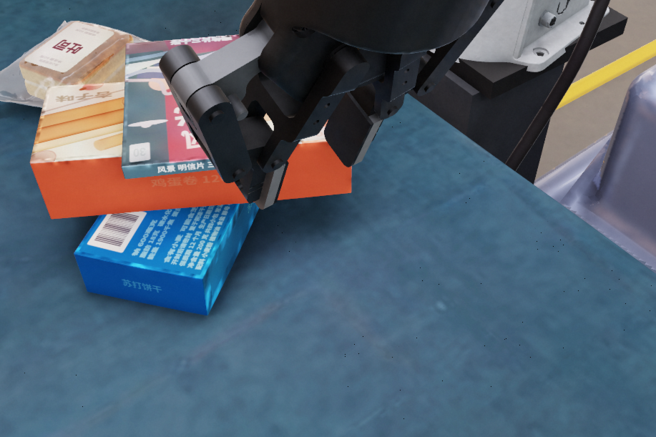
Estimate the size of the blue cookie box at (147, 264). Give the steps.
Real size ≈ 11.4 cm
Edges: (80, 270), (236, 258)
Size in pixels = √((236 - 80)² + (270 - 258)²) = 156 px
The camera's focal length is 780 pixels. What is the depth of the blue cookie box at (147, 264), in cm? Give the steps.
Distance = focal length · real size / size in pixels = 780 · 11.4 / 156 = 57.0 cm
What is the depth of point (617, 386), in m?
0.546
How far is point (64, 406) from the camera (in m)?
0.523
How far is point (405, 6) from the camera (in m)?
0.209
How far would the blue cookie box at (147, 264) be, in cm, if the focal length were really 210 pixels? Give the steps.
Distance = focal length · real size / size in pixels = 210 · 11.4 / 156 = 15.3 cm
